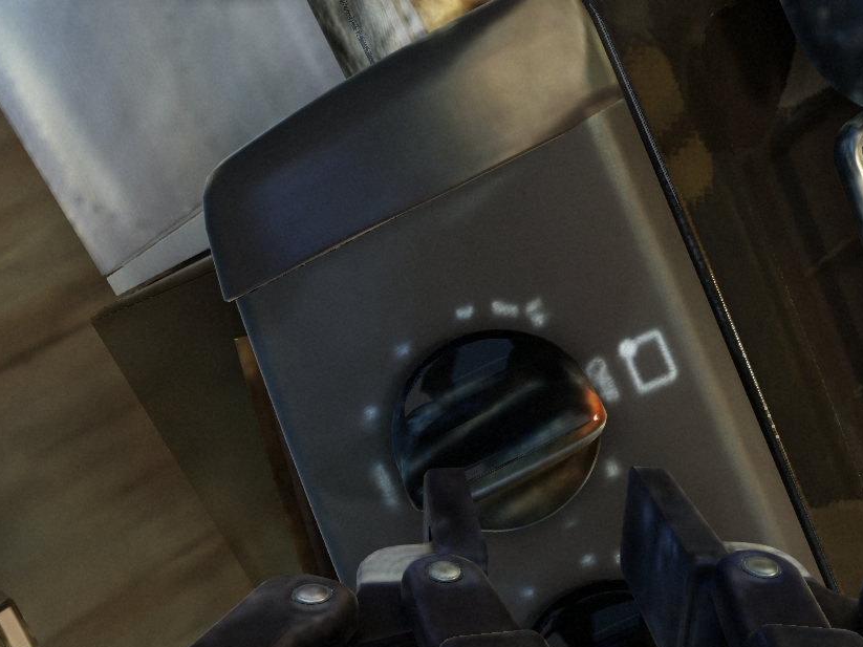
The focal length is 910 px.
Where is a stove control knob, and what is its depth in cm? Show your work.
Pixel: (459, 403)
Endpoints: (398, 396), (595, 461)
Span in pixels = √((595 - 398)² + (461 - 396)²) = 207 px
True span ≈ 5.3 cm
Distance from the camera = focal length × true span / span in pixels = 910 × 5.3 / 207 = 23.3 cm
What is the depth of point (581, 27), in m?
0.22
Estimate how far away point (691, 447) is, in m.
0.24
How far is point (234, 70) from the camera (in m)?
0.38
